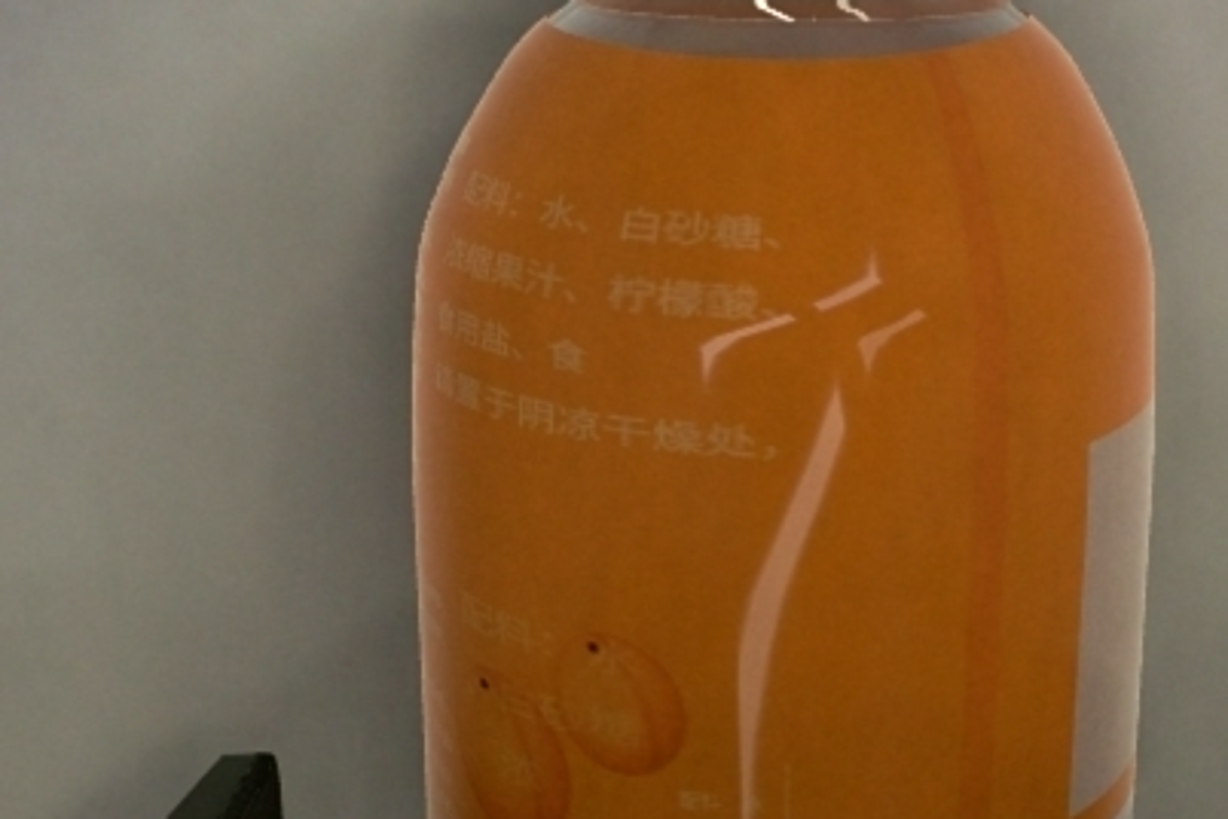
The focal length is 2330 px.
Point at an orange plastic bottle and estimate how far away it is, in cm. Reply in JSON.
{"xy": [783, 368], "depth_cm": 16.8}
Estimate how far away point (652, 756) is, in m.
0.179
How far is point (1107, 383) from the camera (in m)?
0.180
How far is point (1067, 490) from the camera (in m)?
0.179
